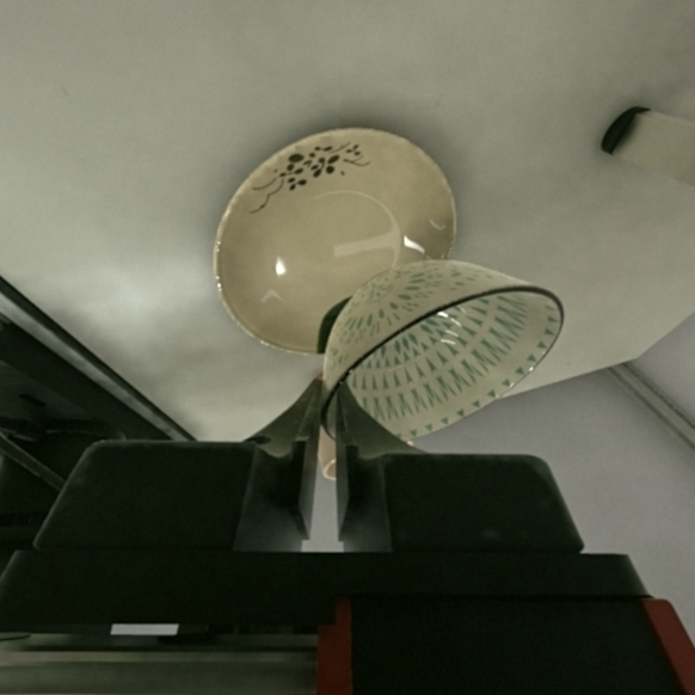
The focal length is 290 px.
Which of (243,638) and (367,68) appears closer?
(243,638)

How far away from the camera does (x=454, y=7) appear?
0.129m

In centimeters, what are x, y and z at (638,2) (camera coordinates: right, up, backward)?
(13.3, 15.7, -14.8)

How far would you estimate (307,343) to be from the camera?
0.757ft

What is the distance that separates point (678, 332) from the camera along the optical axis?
0.507 meters

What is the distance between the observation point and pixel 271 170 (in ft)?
0.439

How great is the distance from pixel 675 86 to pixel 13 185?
0.346m

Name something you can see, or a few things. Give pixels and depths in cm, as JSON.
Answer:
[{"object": "green patterned bowl", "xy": [469, 343], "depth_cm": 18.1}]

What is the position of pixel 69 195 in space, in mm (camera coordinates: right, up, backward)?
(-127, 69, -133)

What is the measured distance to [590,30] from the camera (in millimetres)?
150

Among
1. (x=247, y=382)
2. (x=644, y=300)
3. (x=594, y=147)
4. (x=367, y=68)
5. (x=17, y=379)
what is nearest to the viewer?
(x=367, y=68)

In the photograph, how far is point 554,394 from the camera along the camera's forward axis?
0.581 m

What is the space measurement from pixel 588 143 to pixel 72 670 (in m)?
0.287

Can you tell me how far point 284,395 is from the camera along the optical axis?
0.306 meters

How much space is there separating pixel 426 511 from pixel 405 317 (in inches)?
2.95

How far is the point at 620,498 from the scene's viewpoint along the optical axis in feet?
1.513

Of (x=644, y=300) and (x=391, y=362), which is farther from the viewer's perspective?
(x=644, y=300)

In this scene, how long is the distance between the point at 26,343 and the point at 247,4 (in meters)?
0.212
